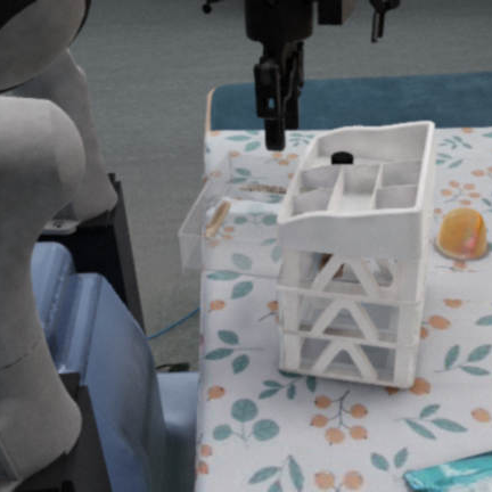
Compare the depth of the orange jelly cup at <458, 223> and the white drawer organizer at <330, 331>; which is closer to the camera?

the white drawer organizer

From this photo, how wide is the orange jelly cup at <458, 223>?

approximately 3.3 inches

